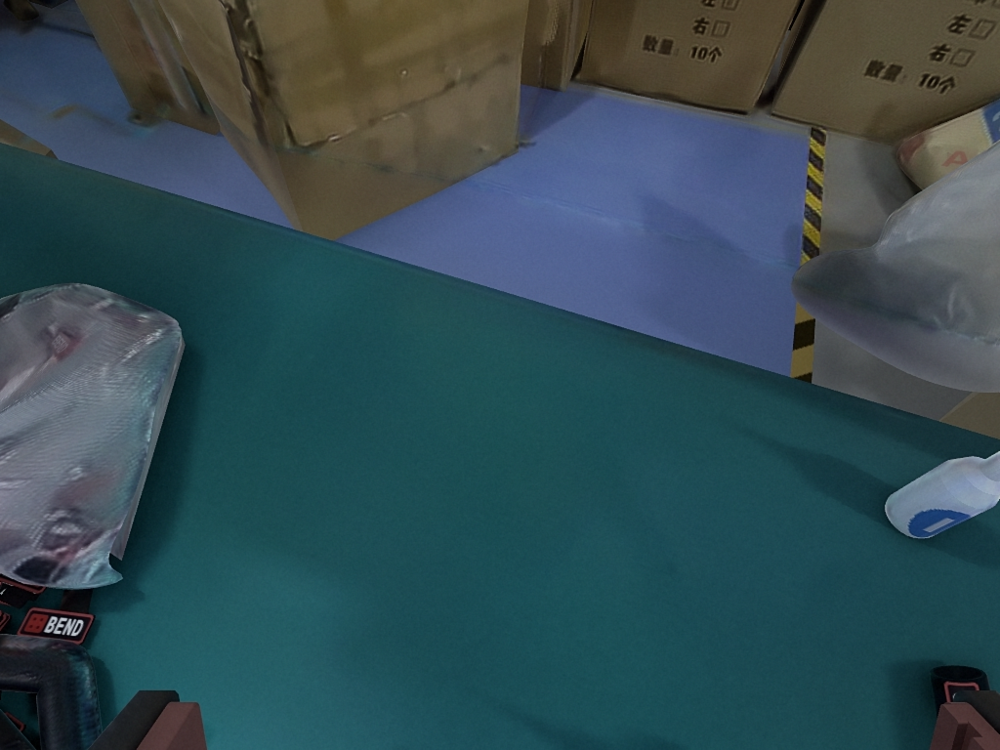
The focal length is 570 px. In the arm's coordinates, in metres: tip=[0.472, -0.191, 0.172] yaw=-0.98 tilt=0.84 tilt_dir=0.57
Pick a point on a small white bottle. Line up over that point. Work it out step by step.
Small white bottle: pixel (953, 504)
Spot straight below the gripper: (503, 721)
Error right in the picture ~ 0.237 m
Error up in the picture ~ 0.096 m
Picture right, in the arm's axes = (cos(yaw), sin(yaw)) = (cos(-0.98), sin(-0.98)) = (0.557, -0.830)
Picture up, in the arm's axes = (-sin(yaw), cos(yaw)) = (0.830, 0.557)
Move = error right * picture right + error up * picture up = 0.237 * (0.557, -0.830) + 0.096 * (0.830, 0.557) = (0.212, -0.143) m
Goal = tip + move = (0.472, -0.191) + (0.212, -0.143) = (0.684, -0.334) m
Length of the move = sqrt(0.212**2 + (-0.143)**2) = 0.256 m
Lined up before the move (within 0.02 m)? 0.256 >= 0.02, so no
